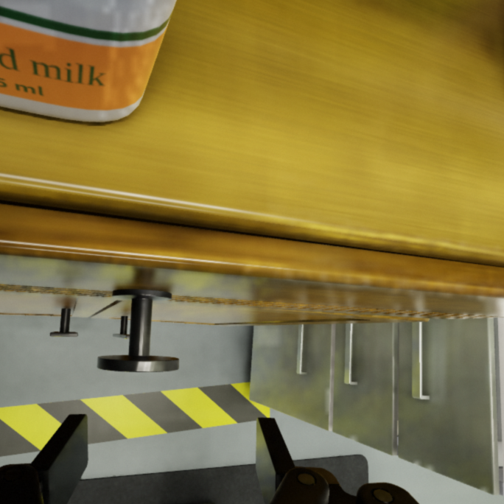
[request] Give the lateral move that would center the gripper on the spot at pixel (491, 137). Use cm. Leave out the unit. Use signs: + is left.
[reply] -15.1
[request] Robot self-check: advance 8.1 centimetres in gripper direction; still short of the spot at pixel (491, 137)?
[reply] No.
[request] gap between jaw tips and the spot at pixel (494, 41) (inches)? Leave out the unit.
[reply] 9.7
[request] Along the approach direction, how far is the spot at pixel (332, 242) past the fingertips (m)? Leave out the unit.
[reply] 0.006
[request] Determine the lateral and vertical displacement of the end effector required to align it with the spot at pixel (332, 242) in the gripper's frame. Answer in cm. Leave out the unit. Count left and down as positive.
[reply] [-6.5, -7.8]
